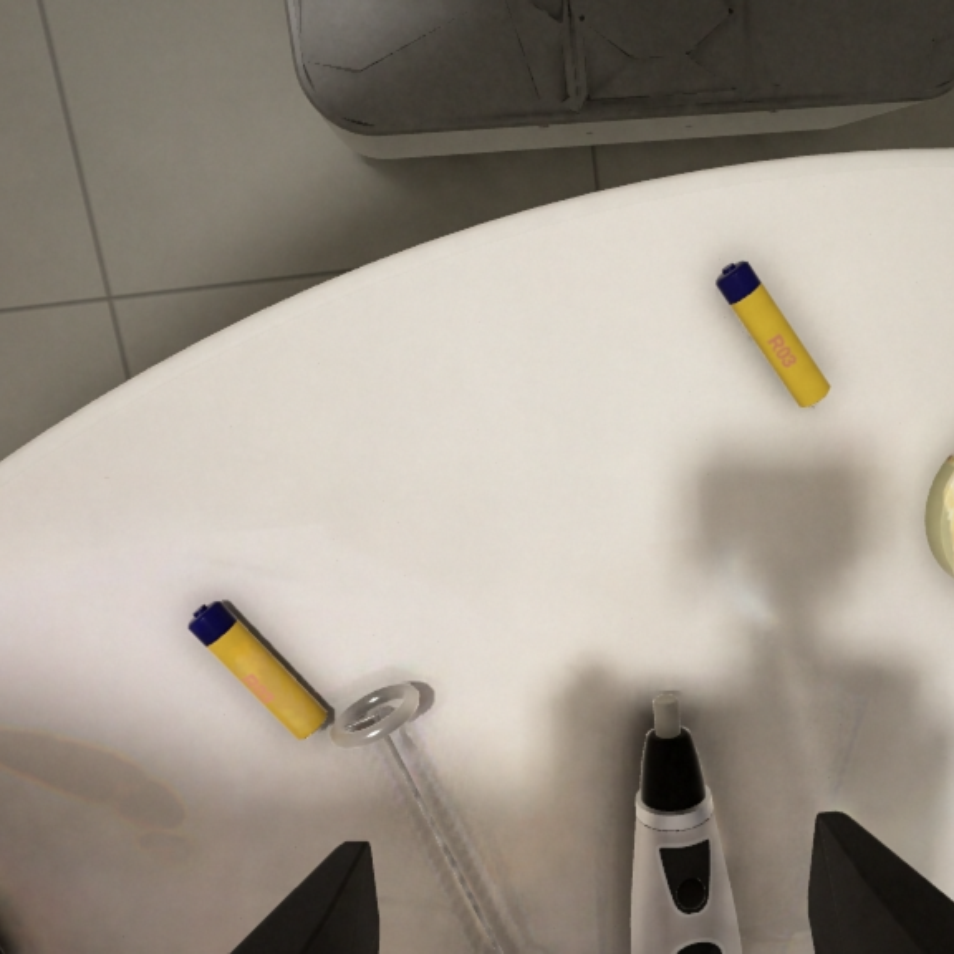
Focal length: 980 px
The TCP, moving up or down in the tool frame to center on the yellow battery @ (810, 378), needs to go 1 centimeter up.
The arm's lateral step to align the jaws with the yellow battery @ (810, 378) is 6 centimeters to the right.
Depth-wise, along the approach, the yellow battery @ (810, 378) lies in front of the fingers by 16 centimeters.
